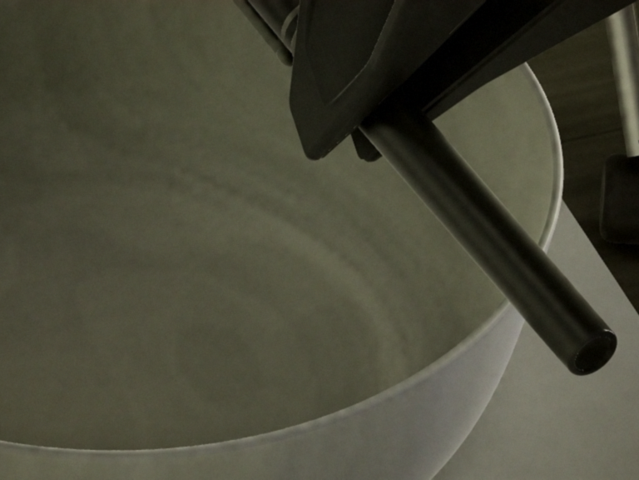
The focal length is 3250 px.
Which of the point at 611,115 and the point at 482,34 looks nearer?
the point at 482,34

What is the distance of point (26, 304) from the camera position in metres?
0.691

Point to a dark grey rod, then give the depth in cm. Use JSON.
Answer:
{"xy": [492, 237], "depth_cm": 52.4}

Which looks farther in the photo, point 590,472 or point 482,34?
point 590,472

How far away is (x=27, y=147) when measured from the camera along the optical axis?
0.714 meters

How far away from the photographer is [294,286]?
696mm

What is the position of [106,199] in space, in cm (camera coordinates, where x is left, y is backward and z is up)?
(4.7, -71.3, 0.9)

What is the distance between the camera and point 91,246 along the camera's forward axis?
0.705 m

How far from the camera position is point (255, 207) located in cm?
71.1

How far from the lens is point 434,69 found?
550 mm

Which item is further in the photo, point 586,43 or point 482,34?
point 586,43

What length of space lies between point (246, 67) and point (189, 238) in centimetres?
4.0

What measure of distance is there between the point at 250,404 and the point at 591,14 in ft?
0.534

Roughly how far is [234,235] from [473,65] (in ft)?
0.566

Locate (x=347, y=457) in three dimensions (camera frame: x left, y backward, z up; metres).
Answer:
(-0.005, -0.589, -0.039)

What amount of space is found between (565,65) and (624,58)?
0.185 metres

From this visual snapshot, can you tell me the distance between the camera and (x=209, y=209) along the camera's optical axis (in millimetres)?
712

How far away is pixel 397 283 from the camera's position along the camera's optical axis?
69.0 cm
